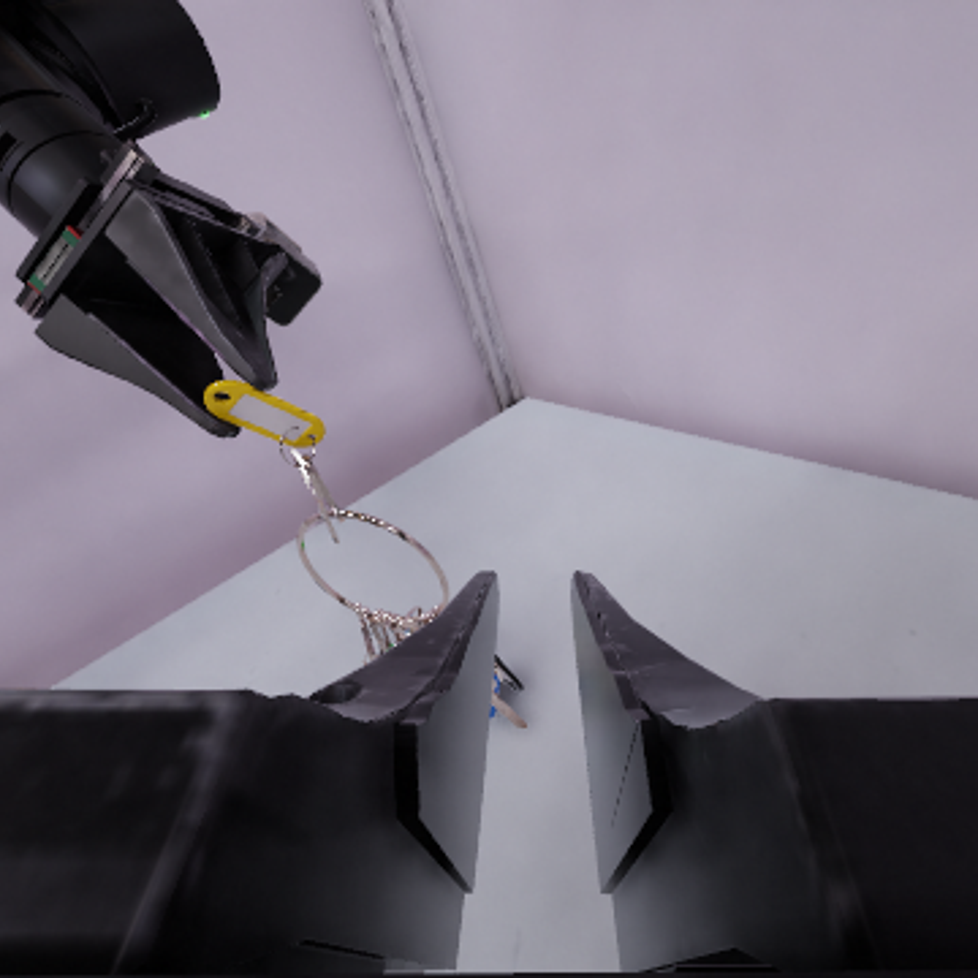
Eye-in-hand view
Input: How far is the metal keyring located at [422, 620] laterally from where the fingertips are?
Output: 6.3 cm left.
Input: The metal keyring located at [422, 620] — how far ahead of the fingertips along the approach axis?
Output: 6.8 cm.
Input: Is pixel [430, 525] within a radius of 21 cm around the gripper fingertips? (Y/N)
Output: N.
